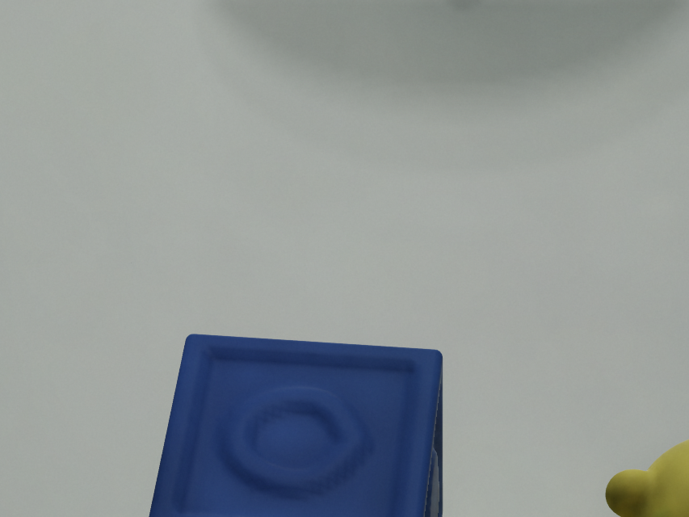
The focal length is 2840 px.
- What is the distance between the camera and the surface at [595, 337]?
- It's roughly 74.1 cm from the lens.
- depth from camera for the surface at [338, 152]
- About 79.3 cm from the camera.
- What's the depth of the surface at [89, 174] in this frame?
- That's 79.0 cm.
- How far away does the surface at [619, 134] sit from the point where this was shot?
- Approximately 79.5 cm.
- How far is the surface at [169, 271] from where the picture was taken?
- About 76.2 cm from the camera.
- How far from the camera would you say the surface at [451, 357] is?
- Looks like 73.8 cm.
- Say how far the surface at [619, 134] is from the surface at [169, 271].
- Roughly 13.4 cm.
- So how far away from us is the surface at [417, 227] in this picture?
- It's roughly 77.2 cm from the lens.
